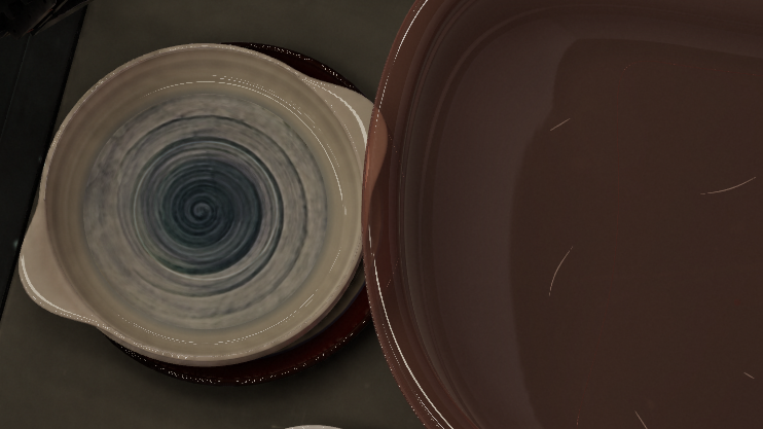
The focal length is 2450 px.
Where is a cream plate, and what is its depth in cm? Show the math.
Location: (190, 238)
Edges: (161, 361), (247, 48)
Apparent size = √((247 - 161)² + (361 - 48)²) = 325 px
Real size ≈ 19.0 cm
Depth = focal length × real size / apparent size = 2450 × 19.0 / 325 = 143.2 cm
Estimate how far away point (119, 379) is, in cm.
140.7
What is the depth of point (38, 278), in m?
1.371
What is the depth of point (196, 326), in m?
1.390
